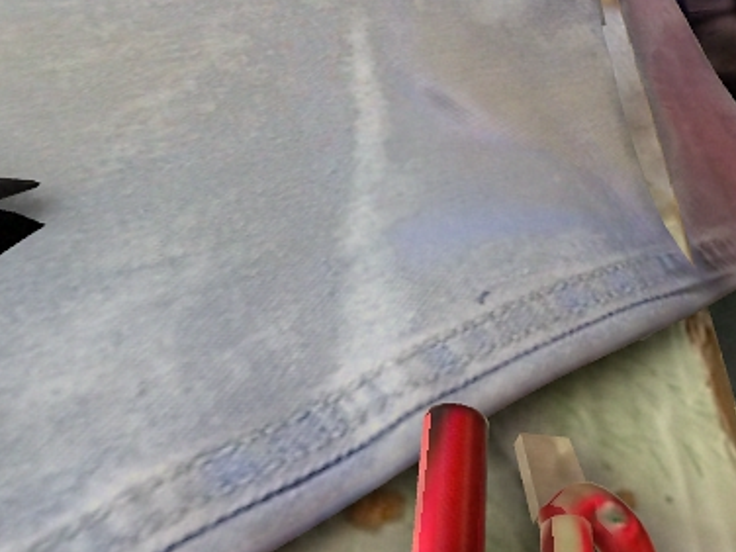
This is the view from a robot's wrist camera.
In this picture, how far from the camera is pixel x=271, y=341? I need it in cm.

14.7 centimeters

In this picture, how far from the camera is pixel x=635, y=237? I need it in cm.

17.4 centimeters

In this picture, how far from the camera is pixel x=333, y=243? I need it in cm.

16.4 centimeters

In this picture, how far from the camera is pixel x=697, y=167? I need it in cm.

21.9 centimeters

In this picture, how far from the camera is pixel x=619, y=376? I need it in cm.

15.3 centimeters

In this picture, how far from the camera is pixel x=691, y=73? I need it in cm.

26.4 centimeters

